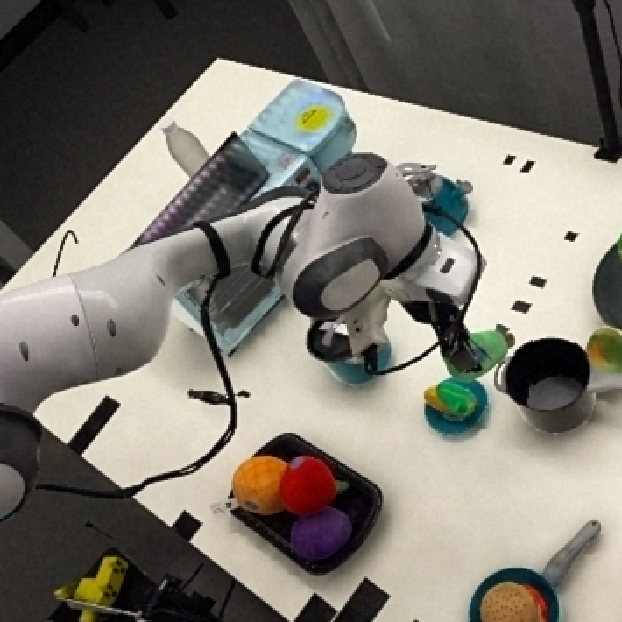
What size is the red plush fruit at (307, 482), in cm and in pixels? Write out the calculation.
Real size ≈ 7.9 cm
Opposite edges: (307, 457), (307, 515)
Size in pixels = 515 - 457 = 58 px
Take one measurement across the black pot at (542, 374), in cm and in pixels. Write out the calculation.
Real size ≈ 11.9 cm
Opposite edges: (546, 338), (588, 416)
Size in pixels = sqrt((588 - 546)^2 + (416 - 338)^2) = 89 px
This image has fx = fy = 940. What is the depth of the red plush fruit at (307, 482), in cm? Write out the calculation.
Distance = focal length * real size / size in pixels = 940 * 7.9 / 58 = 128.0 cm
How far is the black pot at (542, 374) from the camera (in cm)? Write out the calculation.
Distance = focal length * real size / size in pixels = 940 * 11.9 / 89 = 125.7 cm
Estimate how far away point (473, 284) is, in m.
1.003
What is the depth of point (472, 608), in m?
1.175
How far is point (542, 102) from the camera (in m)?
2.356
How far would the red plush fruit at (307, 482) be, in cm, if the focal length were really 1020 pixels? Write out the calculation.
Distance = focal length * real size / size in pixels = 1020 * 7.9 / 58 = 138.9 cm
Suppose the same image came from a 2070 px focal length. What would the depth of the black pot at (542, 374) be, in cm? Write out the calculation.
Distance = focal length * real size / size in pixels = 2070 * 11.9 / 89 = 276.8 cm
